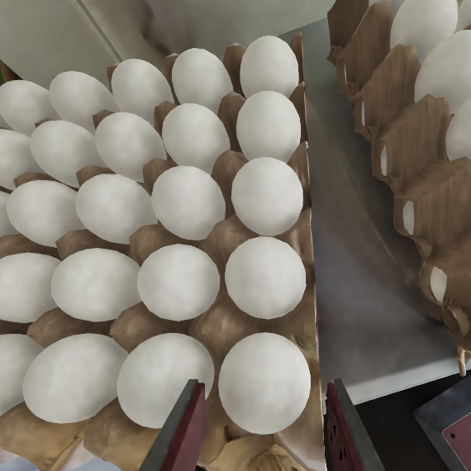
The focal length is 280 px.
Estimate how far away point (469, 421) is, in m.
0.732
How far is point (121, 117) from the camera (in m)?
0.177
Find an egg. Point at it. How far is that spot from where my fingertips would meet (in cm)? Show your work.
Where the fingertips would meet: pixel (265, 405), depth ~ 11.1 cm
Egg: pixel (267, 387), depth ~ 10.9 cm
Ahead = object depth - fingertip depth = 10.9 - 11.1 = -0.2 cm
Right of the fingertips ~ 0.1 cm
Down from the fingertips ~ -0.9 cm
Distance = sqrt(ahead**2 + right**2 + down**2) = sqrt((-0.2)**2 + 0.1**2 + (-0.9)**2) = 0.9 cm
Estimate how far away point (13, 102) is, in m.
0.207
